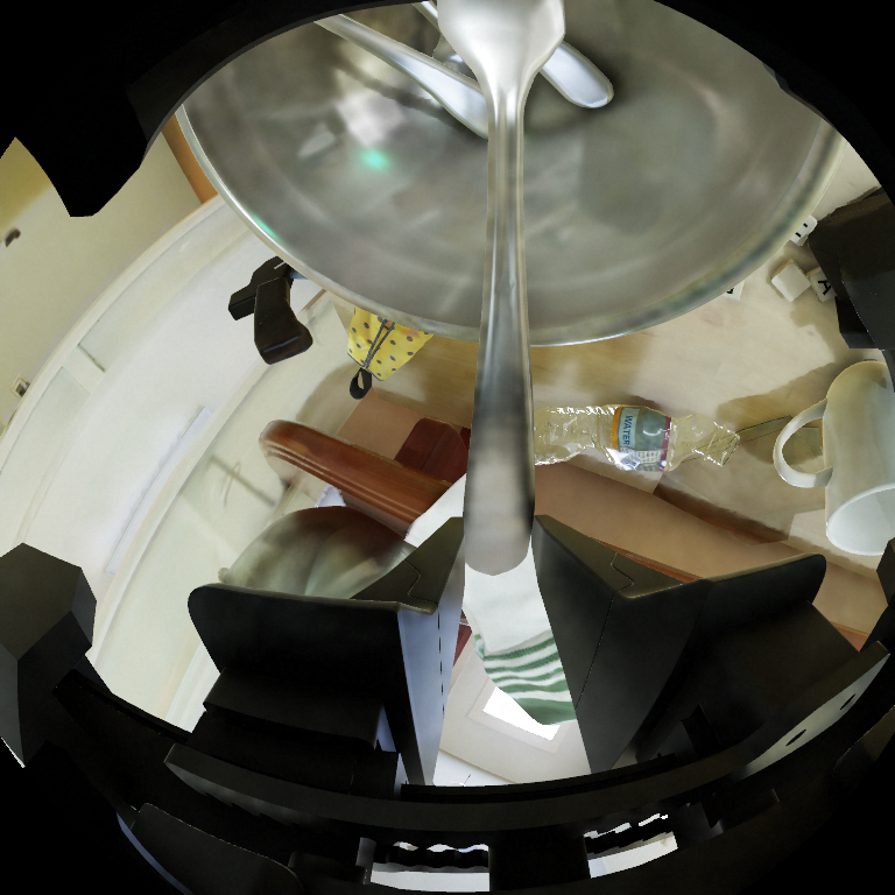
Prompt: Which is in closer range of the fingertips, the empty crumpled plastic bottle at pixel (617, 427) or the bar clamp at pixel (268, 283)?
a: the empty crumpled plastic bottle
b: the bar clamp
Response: a

